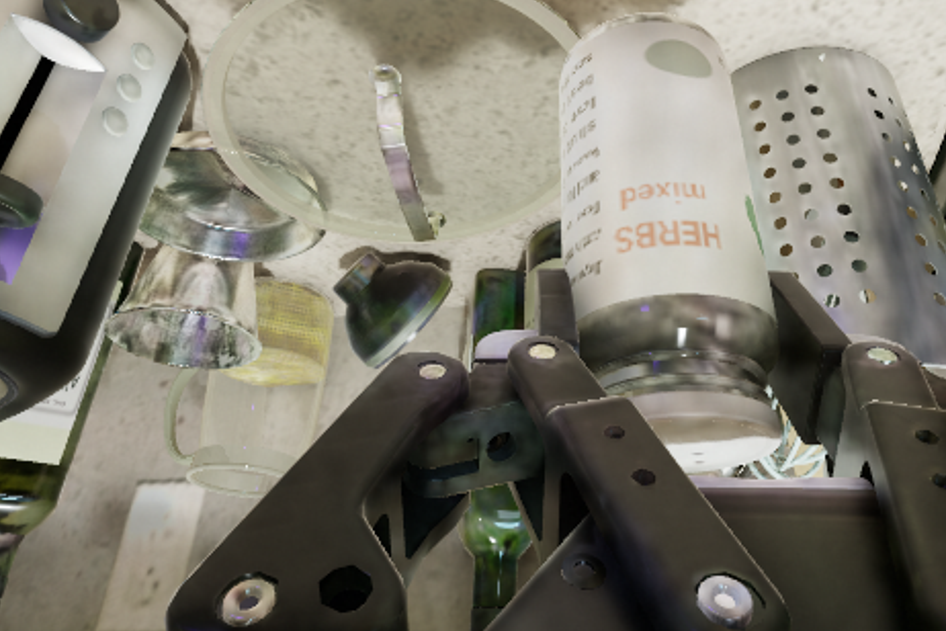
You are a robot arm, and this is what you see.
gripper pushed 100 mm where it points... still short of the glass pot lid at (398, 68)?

Yes

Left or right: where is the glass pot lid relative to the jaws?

Left

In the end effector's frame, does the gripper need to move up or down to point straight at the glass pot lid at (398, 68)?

Up

